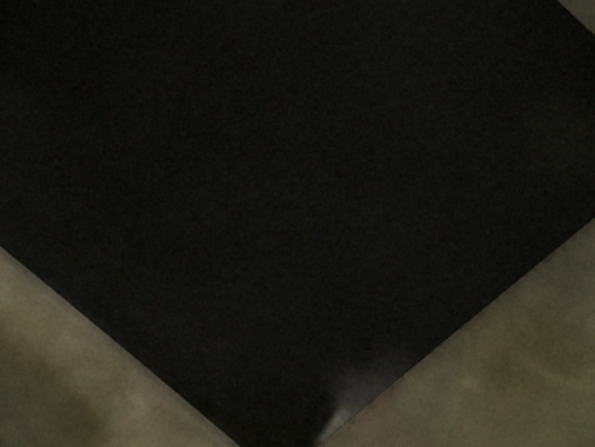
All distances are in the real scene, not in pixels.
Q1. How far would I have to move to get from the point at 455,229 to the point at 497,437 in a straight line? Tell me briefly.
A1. Close to 0.41 metres.

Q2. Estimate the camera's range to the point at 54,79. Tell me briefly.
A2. Looks like 2.77 metres.

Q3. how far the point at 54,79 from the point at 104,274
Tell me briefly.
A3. ~0.37 metres

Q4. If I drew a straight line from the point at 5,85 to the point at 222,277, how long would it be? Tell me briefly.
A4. Estimated: 0.52 metres.

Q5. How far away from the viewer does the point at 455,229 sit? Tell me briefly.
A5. 2.98 metres.

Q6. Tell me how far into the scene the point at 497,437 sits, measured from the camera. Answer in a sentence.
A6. The point at 497,437 sits about 2.92 metres away.

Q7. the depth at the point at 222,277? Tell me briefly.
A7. Around 2.79 metres.

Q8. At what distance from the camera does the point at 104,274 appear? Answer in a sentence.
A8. The point at 104,274 sits about 2.72 metres away.

